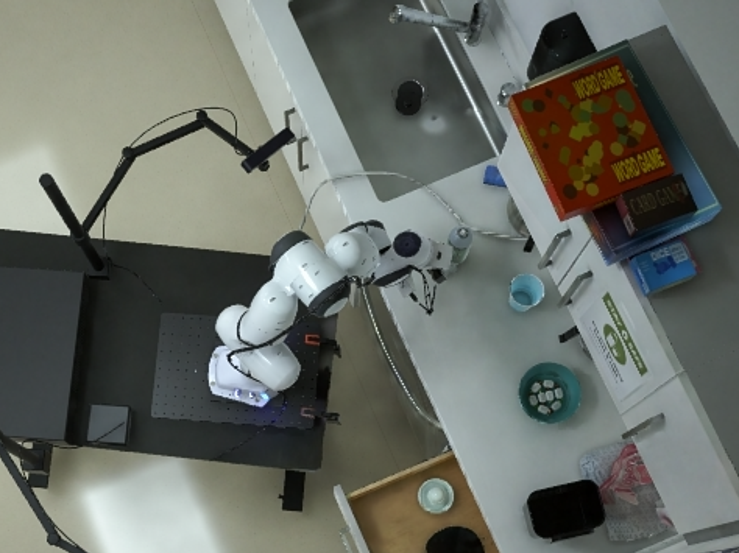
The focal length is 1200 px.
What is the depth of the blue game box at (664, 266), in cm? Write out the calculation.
Real size ≈ 10.7 cm
Edges: (636, 278), (689, 257)
Apparent size = √((689 − 636)² + (278 − 257)²) = 57 px
Depth = focal length × real size ÷ apparent size = 1200 × 10.7 ÷ 57 = 225.3 cm
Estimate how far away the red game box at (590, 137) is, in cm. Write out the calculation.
Real size ≈ 27.2 cm
Edges: (562, 76), (617, 197)
Apparent size = √((617 − 562)² + (197 − 76)²) = 133 px
Depth = focal length × real size ÷ apparent size = 1200 × 27.2 ÷ 133 = 245.4 cm
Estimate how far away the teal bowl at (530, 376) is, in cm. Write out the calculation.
Real size ≈ 17.0 cm
Edges: (550, 361), (550, 423)
Apparent size = 423 − 361 = 62 px
Depth = focal length × real size ÷ apparent size = 1200 × 17.0 ÷ 62 = 329.0 cm
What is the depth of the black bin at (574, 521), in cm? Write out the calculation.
Real size ≈ 20.3 cm
Edges: (525, 521), (603, 503)
Apparent size = √((603 − 525)² + (521 − 503)²) = 80 px
Depth = focal length × real size ÷ apparent size = 1200 × 20.3 ÷ 80 = 304.5 cm
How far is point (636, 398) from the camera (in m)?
2.66
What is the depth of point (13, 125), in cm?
450.7
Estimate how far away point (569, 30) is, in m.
2.94
